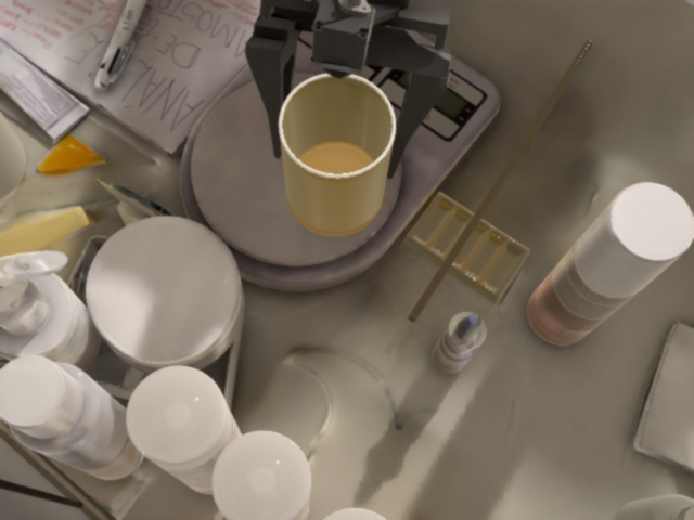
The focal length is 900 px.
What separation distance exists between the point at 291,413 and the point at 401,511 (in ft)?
0.33

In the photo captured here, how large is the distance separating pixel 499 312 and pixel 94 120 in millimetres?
335

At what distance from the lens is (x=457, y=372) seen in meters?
0.63

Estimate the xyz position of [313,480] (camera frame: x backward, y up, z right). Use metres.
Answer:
(-0.603, -0.148, -0.022)

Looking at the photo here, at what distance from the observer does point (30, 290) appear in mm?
482

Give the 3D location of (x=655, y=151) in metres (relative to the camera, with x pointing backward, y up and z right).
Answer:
(-0.695, 0.084, 0.238)

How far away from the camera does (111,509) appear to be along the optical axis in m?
0.59

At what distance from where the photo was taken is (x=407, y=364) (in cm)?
63.2

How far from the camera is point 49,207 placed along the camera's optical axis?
65.7cm

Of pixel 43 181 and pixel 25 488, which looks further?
pixel 25 488

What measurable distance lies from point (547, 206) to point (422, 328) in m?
0.14

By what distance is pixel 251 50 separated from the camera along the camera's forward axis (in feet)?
1.60

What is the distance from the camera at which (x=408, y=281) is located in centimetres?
65.1

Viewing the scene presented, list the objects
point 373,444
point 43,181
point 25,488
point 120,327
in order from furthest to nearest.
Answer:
point 25,488, point 43,181, point 373,444, point 120,327

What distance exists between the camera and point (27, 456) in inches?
49.16

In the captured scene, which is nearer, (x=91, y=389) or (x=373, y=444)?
(x=91, y=389)

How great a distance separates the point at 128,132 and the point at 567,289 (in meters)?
0.35
